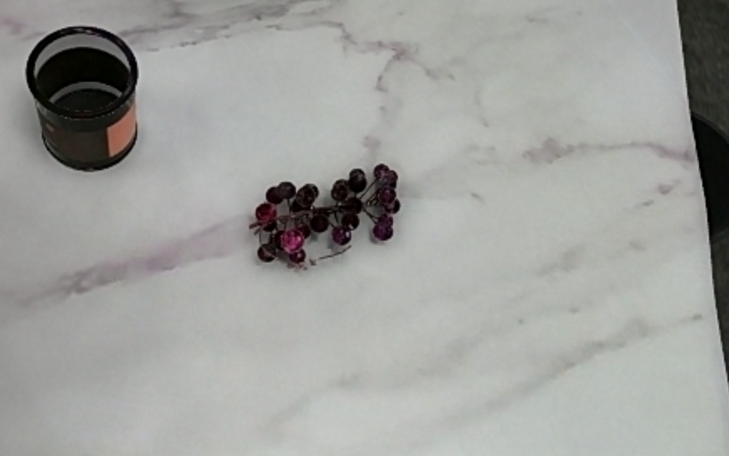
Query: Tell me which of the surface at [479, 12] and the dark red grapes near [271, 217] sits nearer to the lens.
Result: The dark red grapes near [271, 217].
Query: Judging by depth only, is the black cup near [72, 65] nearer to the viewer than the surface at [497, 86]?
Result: Yep.
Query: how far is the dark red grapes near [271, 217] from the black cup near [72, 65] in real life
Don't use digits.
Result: Twenty-two centimetres.
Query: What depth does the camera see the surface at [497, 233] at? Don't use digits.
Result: Eighty-seven centimetres.
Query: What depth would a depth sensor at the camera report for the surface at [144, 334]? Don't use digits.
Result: Seventy-six centimetres.
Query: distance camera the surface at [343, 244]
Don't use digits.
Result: Eighty-one centimetres.
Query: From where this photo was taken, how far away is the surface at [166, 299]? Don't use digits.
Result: Seventy-eight centimetres.
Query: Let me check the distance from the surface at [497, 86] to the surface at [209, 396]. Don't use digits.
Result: Forty-three centimetres.
